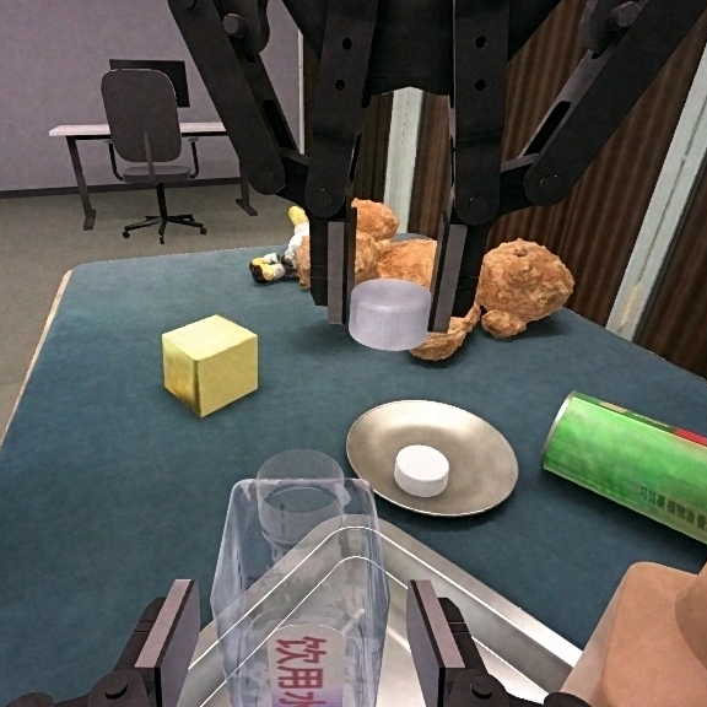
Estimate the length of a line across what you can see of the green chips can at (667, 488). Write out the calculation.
Physical span ≈ 6.2 cm
Edge pixels: (656, 520), (688, 432)
Apparent span = √((688 - 656)² + (520 - 432)²) = 94 px
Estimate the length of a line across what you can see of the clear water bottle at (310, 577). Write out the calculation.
Physical span ≈ 4.6 cm
Edge pixels: (214, 577), (386, 577)
Apparent span = 386 - 214 = 172 px
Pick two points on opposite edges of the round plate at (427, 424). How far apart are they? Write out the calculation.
Physical span ≈ 13.2 cm
Edge pixels: (348, 434), (516, 482)
Apparent span = √((516 - 348)² + (482 - 434)²) = 175 px
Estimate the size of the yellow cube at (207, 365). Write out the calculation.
Physical span ≈ 10.2 cm
Edge pixels: (164, 382), (257, 348)
Apparent span = √((257 - 164)² + (382 - 348)²) = 99 px
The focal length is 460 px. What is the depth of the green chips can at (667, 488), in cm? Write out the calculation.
Depth = focal length × physical span / apparent span = 460 × 6.2 / 94 = 30.3 cm
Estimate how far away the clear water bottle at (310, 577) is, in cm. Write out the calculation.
Depth = focal length × physical span / apparent span = 460 × 4.6 / 172 = 12.3 cm
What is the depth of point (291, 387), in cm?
46.5
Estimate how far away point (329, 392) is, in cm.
45.8
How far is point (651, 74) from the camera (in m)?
0.109
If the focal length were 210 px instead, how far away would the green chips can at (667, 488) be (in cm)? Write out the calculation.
Depth = focal length × physical span / apparent span = 210 × 6.2 / 94 = 13.9 cm
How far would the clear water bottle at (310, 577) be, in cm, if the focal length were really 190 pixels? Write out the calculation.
Depth = focal length × physical span / apparent span = 190 × 4.6 / 172 = 5.1 cm
